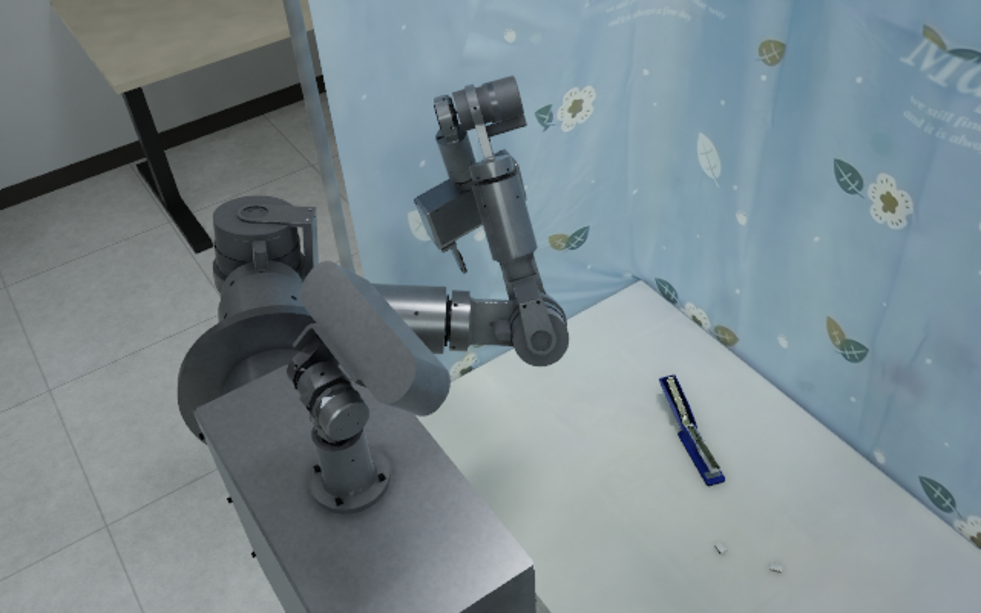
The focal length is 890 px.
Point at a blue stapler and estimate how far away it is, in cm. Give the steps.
Location: (672, 385)
Endpoints: (662, 377), (715, 484)
Apparent span = √((715 − 662)² + (484 − 377)²) = 119 px
True span ≈ 22.4 cm
Depth = focal length × true span ÷ apparent span = 890 × 22.4 ÷ 119 = 167.5 cm
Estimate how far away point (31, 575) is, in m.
2.323
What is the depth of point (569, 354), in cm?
178.6
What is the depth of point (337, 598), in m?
0.707
